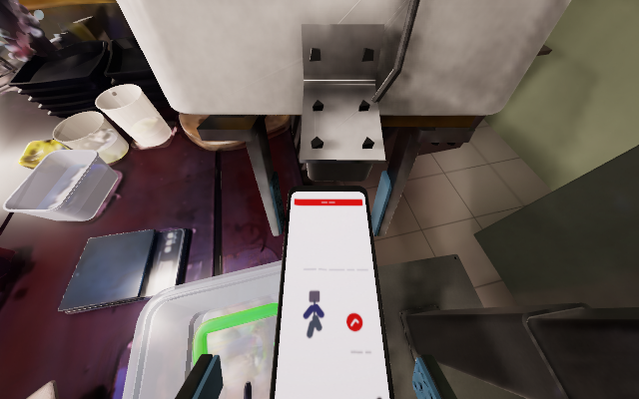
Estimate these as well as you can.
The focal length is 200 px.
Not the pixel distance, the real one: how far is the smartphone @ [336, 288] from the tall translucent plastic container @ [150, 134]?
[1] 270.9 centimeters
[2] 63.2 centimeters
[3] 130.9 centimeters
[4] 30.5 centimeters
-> 2
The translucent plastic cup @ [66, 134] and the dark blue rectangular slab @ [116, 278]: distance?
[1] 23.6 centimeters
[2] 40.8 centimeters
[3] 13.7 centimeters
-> 2
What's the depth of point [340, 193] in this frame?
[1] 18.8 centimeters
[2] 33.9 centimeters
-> 1
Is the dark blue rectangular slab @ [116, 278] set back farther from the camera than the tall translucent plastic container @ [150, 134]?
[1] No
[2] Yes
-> 1
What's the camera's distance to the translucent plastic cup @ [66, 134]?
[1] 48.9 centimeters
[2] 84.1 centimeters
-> 1
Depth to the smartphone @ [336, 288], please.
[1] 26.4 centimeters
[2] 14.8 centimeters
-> 2
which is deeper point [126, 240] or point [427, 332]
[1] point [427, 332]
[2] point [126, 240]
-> 1
